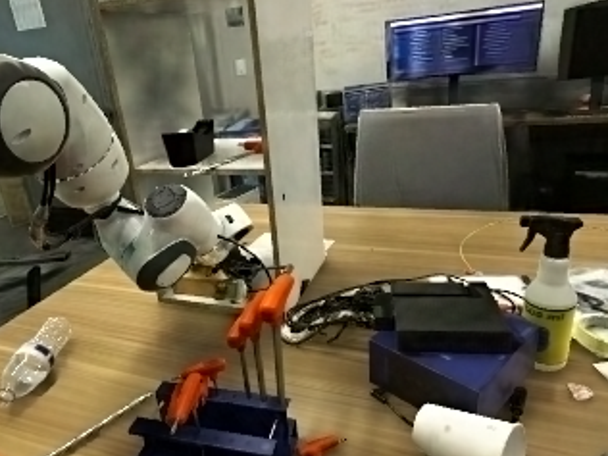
Is distance camera to pixel (304, 291) smaller than 2000mm? Reply YES or NO. YES
How far off is the clear plastic water bottle @ (12, 381) from pixel (283, 262) in millimetres? 509mm
So how far away from us is the clear plastic water bottle @ (12, 381) in this picture in millimetres? 688mm
Compared to pixel (264, 66), how much farther from the lens is pixel (114, 328) in millimetres? 165mm
How far into the scene is pixel (216, 445), counting from the camera in millimetres? 518mm
distance camera pixel (443, 347)
[millimetres] 659mm
What's the distance to pixel (283, 262) from the camera position in millimetres? 882mm
Please determine how far apart pixel (110, 183) and pixel (304, 291) are. [millimetres] 566mm
